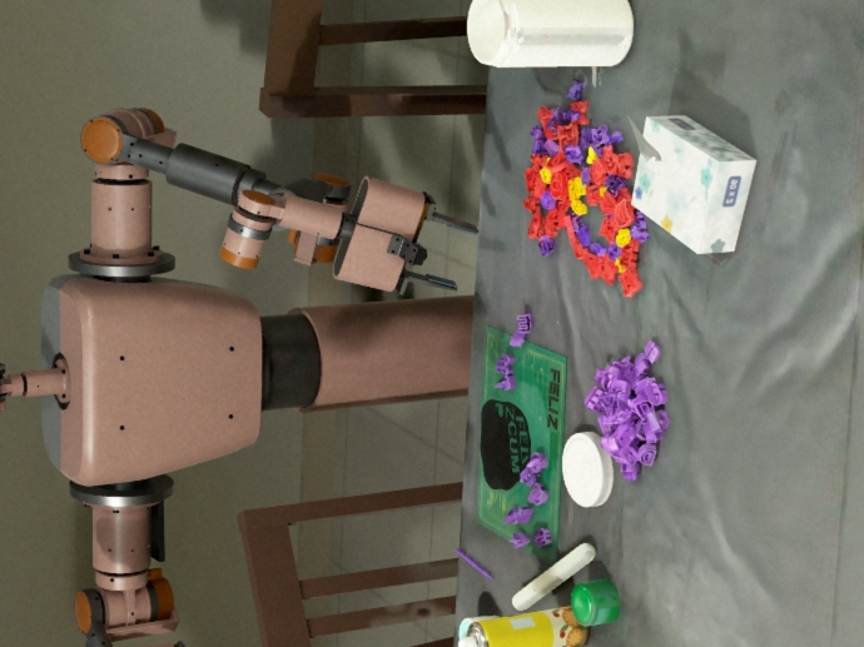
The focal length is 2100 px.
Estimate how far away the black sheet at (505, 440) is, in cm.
310.2
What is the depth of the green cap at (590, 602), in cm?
295.7
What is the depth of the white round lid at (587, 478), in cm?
286.6
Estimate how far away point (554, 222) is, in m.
2.866
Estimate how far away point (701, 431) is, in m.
2.610
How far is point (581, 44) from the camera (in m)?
2.630
